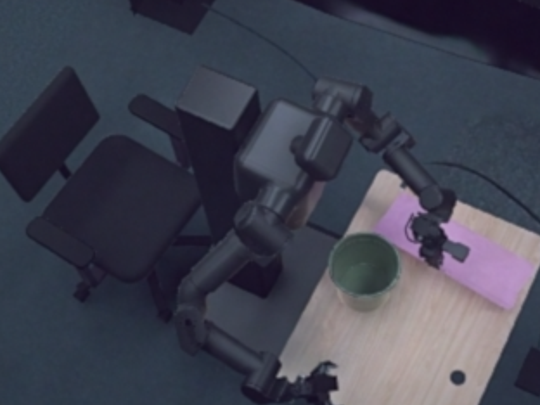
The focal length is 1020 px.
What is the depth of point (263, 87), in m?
4.29
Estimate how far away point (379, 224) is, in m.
3.29
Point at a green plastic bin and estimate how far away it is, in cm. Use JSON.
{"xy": [366, 286], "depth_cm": 321.3}
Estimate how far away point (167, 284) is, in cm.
392.9
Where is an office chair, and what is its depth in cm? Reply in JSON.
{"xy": [120, 206], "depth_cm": 357.8}
